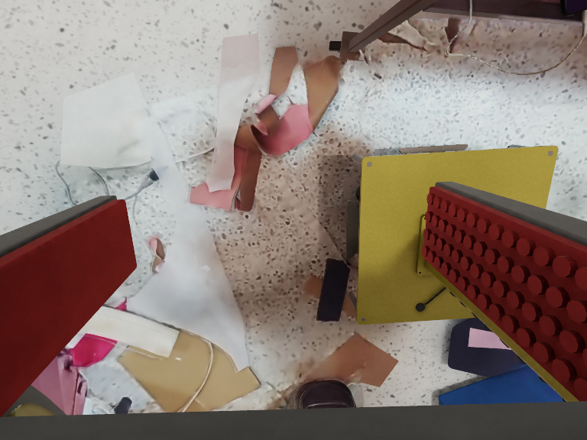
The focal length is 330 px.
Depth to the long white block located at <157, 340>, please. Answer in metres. It's about 1.216 metres away.
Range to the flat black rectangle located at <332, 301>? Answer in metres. 1.295 metres from the camera.
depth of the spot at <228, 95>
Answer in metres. The camera is 1.019 metres from the spot at <228, 95>.
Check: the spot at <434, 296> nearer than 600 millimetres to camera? No
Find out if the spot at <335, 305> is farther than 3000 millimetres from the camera No
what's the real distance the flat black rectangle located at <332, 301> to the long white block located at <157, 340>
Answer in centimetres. Straight line: 68.9 centimetres.
